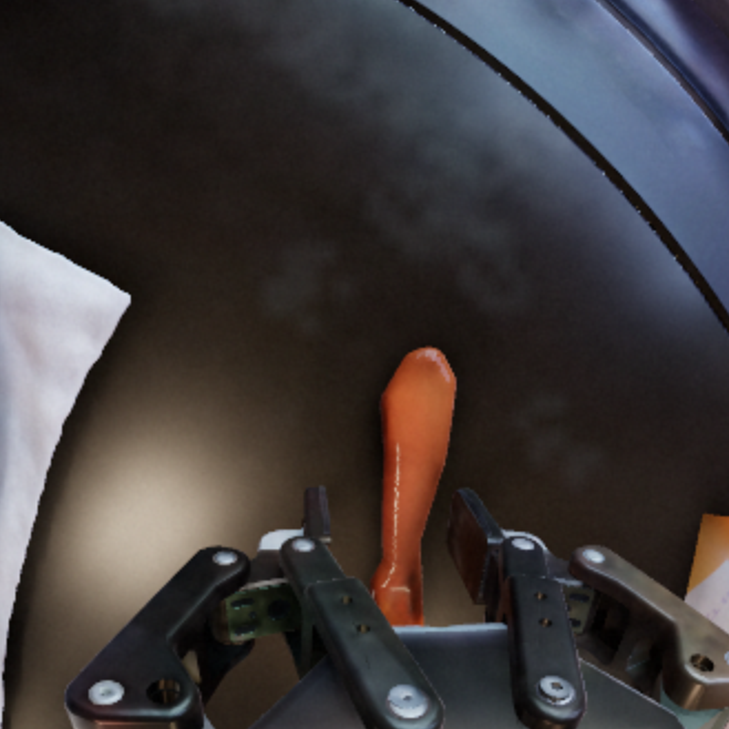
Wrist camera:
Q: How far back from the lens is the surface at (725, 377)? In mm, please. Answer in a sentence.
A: The distance between the lens and the surface at (725, 377) is 185mm.
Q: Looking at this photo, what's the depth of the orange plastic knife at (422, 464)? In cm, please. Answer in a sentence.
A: The camera sees the orange plastic knife at (422, 464) at a depth of 16.9cm.
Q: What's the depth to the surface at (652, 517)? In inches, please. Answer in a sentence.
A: Looking through the camera, the surface at (652, 517) is about 7.5in away.
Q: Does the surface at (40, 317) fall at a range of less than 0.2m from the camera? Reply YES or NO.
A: YES
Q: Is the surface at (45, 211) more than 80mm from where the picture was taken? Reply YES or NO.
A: YES
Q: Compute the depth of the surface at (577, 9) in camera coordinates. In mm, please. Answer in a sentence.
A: From the lens, the surface at (577, 9) is about 448mm away.
